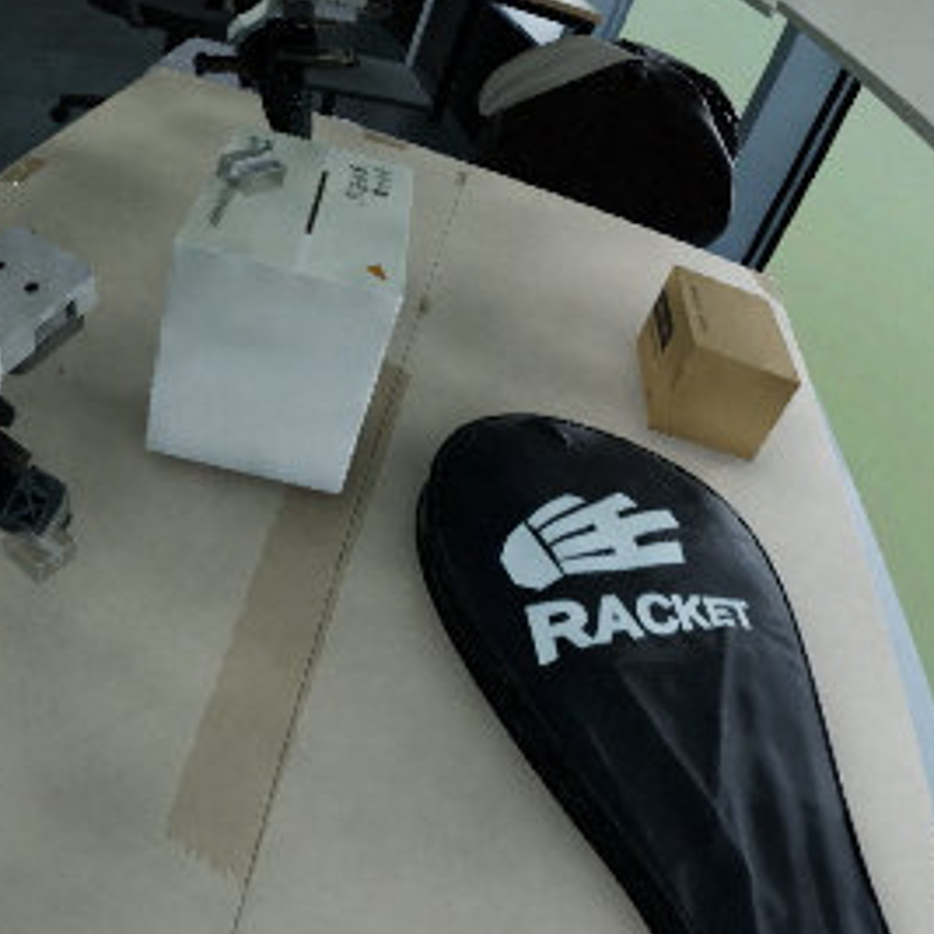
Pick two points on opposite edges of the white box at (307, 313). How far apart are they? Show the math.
Physical size ~ 12.0 cm
Endpoints: (168, 279), (391, 335)
Size in the image = sqrt((391 - 168)**2 + (335 - 279)**2) = 230 px
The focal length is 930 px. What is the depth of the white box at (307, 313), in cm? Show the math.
Distance from the camera = focal length * physical size / size in the image = 930 * 12.0 / 230 = 48.5 cm
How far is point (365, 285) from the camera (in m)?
0.466
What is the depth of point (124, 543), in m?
0.464
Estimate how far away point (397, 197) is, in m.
0.558
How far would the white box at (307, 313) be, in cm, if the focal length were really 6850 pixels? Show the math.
Distance from the camera = focal length * physical size / size in the image = 6850 * 12.0 / 230 = 357.4 cm
